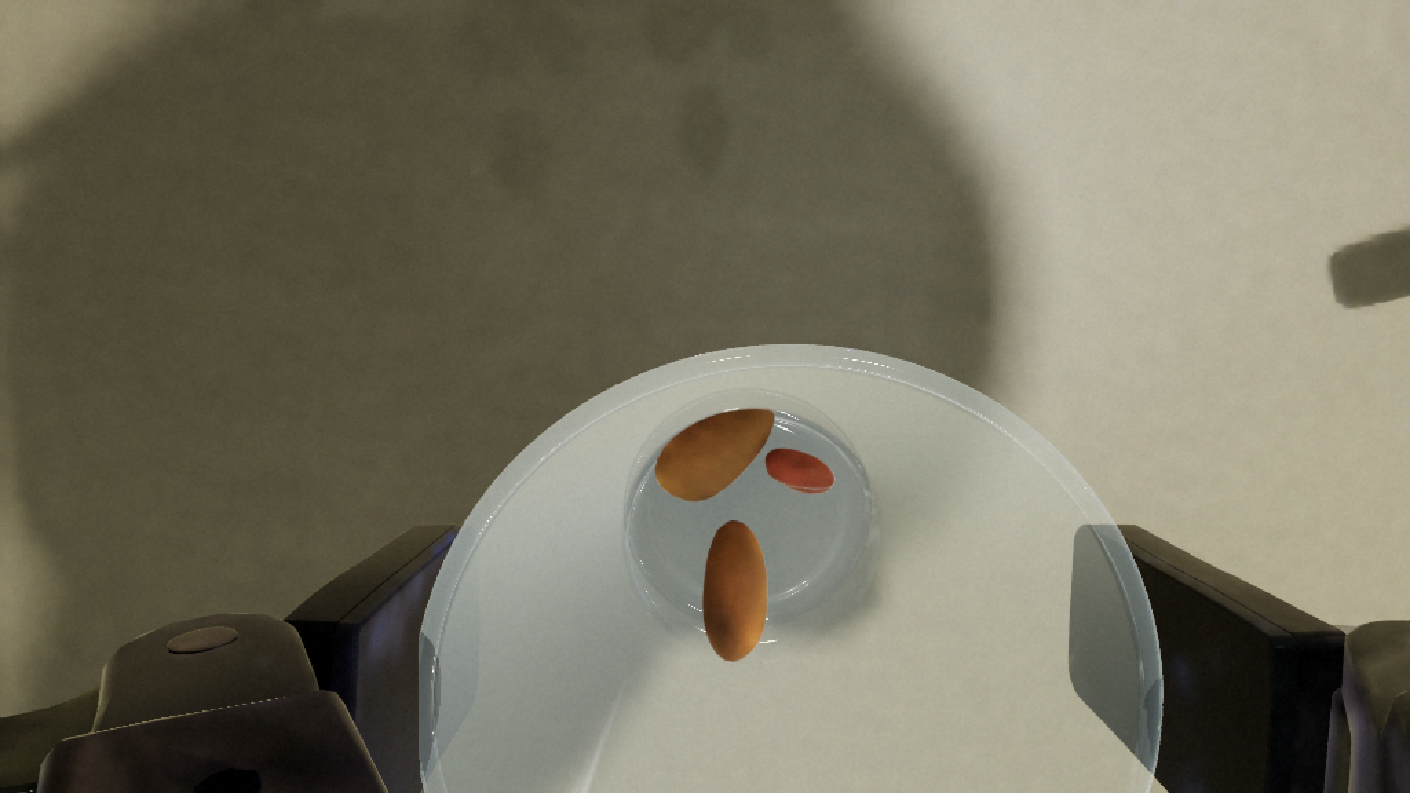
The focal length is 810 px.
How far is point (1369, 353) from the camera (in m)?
0.208
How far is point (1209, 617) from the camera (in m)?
0.073
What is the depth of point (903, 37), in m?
0.197
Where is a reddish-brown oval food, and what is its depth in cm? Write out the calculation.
Position in the image: (817, 478)
Endpoints: (765, 455), (832, 485)
Size in pixels = sqrt((832 - 765)^2 + (485 - 455)^2) = 73 px
Real size ≈ 1.3 cm
Distance = focal length * real size / size in pixels = 810 * 1.3 / 73 = 14.4 cm
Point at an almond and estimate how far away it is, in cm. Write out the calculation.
Position in the image: (737, 621)
Endpoints: (735, 520), (735, 662)
Size in pixels = 662 - 520 = 142 px
Real size ≈ 2.5 cm
Distance = focal length * real size / size in pixels = 810 * 2.5 / 142 = 14.3 cm
